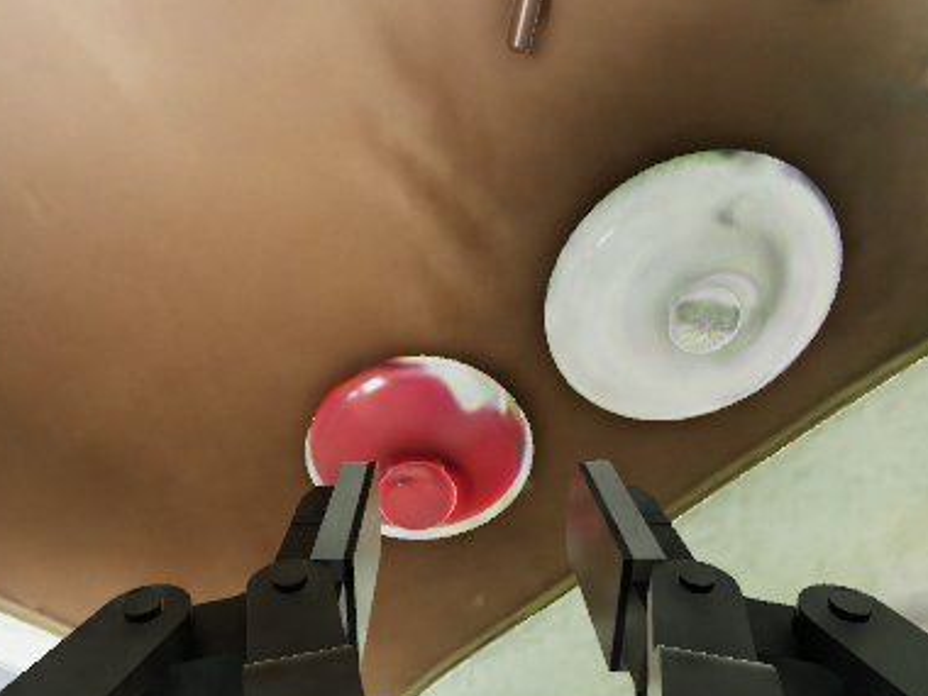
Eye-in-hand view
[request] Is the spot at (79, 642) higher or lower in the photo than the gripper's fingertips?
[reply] In the photo, the spot at (79, 642) appears lower than the gripper's fingertips.
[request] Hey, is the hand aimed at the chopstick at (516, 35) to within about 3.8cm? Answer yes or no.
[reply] no
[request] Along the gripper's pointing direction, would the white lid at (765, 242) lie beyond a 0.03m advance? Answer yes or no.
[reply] yes
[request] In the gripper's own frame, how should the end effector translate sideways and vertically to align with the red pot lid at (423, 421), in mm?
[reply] It's 12mm left and 14mm down in the gripper's frame.
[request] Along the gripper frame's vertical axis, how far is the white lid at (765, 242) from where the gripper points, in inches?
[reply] The up/down offset of the white lid at (765, 242) from the tool axis, in the gripper's frame, is 1.7in up.
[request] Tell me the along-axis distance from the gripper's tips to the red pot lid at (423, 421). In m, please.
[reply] 0.084m along the approach axis.
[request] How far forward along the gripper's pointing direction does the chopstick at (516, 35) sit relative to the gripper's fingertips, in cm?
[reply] Approximately 6.8cm.
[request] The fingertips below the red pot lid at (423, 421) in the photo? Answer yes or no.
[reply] Yes.
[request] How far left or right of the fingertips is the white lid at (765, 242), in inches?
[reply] I'd say 3.4in right.
